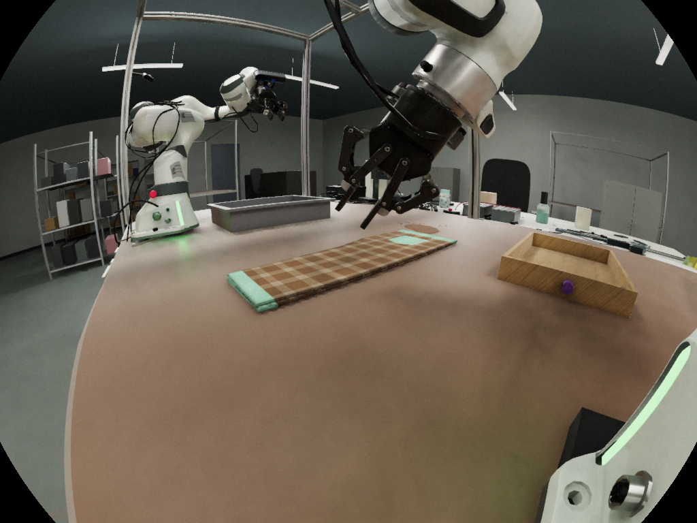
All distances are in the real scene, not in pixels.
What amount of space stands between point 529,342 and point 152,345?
37.5 cm

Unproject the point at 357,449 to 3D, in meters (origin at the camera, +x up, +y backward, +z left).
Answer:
(-0.109, -0.131, -0.005)

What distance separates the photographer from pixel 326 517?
0.089 metres

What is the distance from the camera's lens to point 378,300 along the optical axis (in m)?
0.324

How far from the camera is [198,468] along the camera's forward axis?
0.105m

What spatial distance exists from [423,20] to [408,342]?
0.317 m

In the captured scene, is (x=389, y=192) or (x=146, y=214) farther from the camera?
(x=146, y=214)

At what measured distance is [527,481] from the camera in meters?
0.091

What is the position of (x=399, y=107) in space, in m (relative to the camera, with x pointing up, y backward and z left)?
(0.164, -0.254, -0.055)

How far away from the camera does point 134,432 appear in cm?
11.4

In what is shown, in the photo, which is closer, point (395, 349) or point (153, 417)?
point (153, 417)

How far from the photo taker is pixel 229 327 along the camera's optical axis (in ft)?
0.844

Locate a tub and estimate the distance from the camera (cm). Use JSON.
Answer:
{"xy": [288, 210], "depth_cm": 81.9}

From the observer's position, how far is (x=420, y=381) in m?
0.187

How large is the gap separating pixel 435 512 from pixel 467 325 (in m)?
0.200

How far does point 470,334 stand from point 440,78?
10.13 inches

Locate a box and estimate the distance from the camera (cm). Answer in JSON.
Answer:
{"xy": [571, 281], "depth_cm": 29.1}

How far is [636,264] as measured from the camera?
1.475 ft

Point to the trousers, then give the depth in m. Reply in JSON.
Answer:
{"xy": [339, 268], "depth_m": 0.406}

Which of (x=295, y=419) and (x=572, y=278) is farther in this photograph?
(x=572, y=278)
